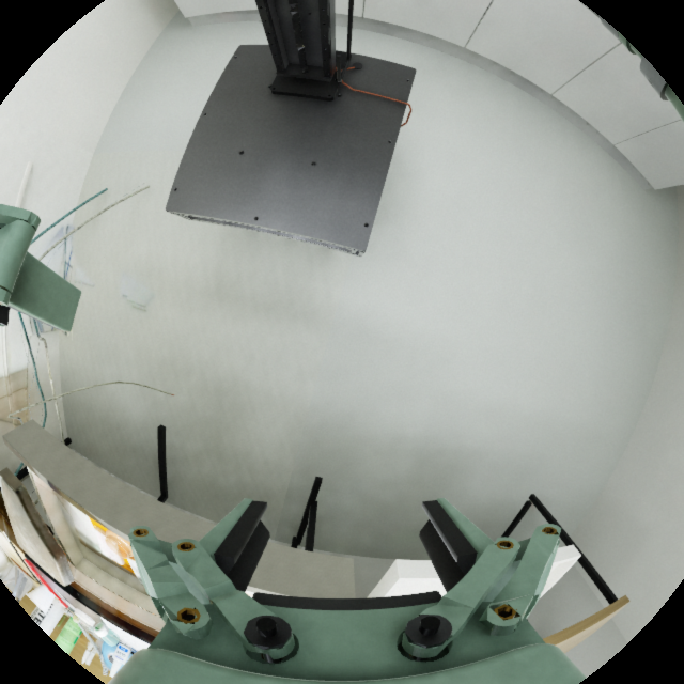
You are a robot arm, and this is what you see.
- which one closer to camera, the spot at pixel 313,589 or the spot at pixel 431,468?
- I'd say the spot at pixel 313,589.
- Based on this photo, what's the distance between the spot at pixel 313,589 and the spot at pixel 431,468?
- That's roughly 969 mm.
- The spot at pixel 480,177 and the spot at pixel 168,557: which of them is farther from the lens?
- The spot at pixel 480,177 is the farther one.
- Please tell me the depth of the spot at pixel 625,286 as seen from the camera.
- About 998 mm.
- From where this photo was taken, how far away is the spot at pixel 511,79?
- That's 774 mm.
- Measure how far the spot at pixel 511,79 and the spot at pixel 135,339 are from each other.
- 2123 mm
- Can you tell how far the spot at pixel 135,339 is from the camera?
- Its depth is about 1028 mm.
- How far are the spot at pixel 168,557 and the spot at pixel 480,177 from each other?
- About 1273 mm apart.
